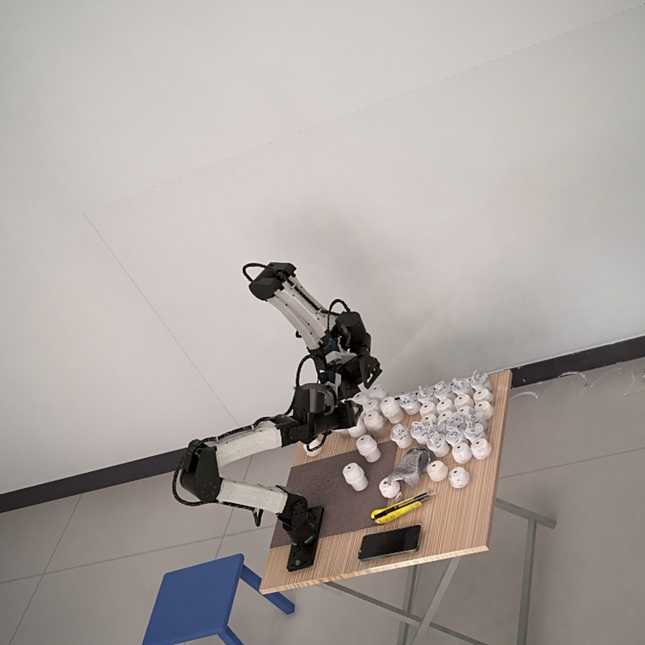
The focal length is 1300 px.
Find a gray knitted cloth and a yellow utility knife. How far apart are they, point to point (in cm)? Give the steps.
Gray knitted cloth: at (408, 474), depth ~ 317.8 cm
Yellow utility knife: at (390, 516), depth ~ 313.4 cm
Offset in the image plane ~ 10.7 cm
Depth offset = 317.8 - 313.4 = 4.4 cm
Distance = sqrt(offset in the image plane**2 + depth offset**2) = sqrt(10.7**2 + 4.4**2) = 11.6 cm
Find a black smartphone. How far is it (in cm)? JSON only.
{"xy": [374, 548], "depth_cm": 307.2}
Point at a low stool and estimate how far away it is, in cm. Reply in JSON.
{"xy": [188, 612], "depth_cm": 367.4}
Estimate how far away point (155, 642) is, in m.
3.647
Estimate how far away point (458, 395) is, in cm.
335.8
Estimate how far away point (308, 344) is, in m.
3.629
